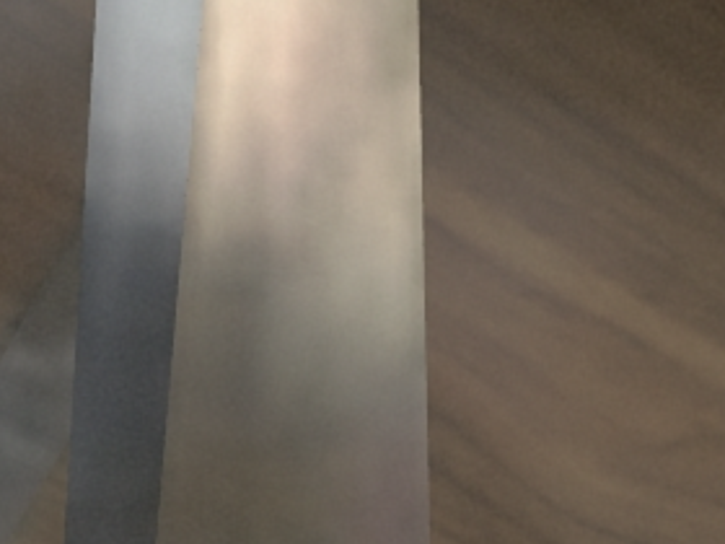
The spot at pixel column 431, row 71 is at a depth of 18.2 centimeters.
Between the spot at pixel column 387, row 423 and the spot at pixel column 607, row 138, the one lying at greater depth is the spot at pixel column 607, row 138.
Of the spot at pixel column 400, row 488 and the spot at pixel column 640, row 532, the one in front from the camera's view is the spot at pixel column 400, row 488.
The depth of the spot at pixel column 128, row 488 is 6.4 centimeters.
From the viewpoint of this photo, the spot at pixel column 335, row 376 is 6.0 centimeters away.
